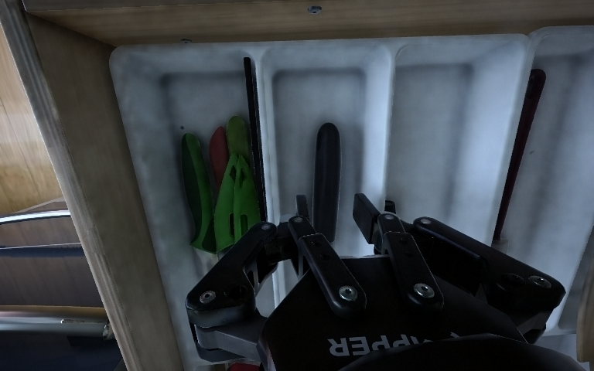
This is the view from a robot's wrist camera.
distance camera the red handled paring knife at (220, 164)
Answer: The red handled paring knife at (220, 164) sits about 198 mm away.
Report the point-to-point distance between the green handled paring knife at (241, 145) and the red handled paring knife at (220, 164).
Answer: It's about 26 mm.
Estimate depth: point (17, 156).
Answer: Somewhere near 909 mm.
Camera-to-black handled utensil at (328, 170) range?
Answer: Maybe 186 mm.
